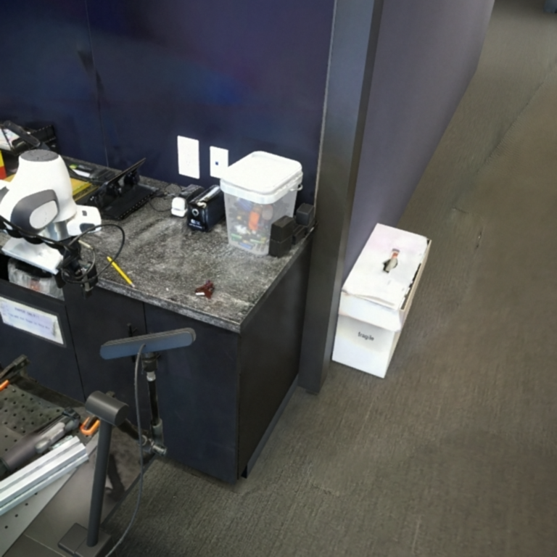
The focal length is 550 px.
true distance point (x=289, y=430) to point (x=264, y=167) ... 3.7 ft
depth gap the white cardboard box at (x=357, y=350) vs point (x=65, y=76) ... 1.5 ft
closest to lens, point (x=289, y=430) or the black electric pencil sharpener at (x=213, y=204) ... the black electric pencil sharpener at (x=213, y=204)
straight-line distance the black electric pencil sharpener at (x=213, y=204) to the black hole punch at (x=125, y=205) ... 1.1 ft
